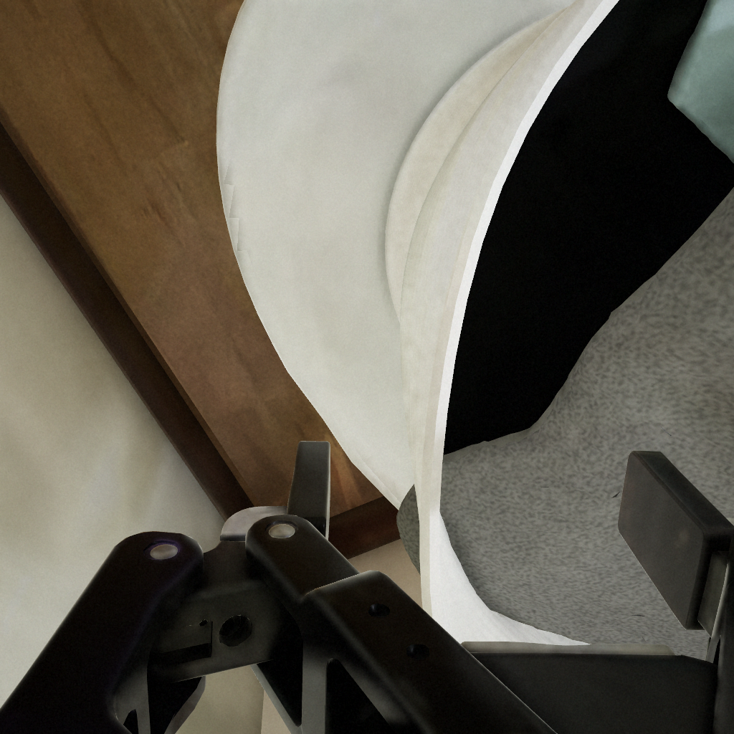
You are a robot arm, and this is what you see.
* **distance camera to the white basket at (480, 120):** 215 mm
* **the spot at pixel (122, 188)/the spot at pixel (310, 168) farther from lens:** the spot at pixel (122, 188)
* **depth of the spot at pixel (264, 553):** 109 mm
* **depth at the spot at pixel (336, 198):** 506 mm
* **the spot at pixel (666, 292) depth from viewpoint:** 245 mm
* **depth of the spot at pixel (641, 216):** 334 mm
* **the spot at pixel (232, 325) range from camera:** 1010 mm
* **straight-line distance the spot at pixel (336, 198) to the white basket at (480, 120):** 299 mm
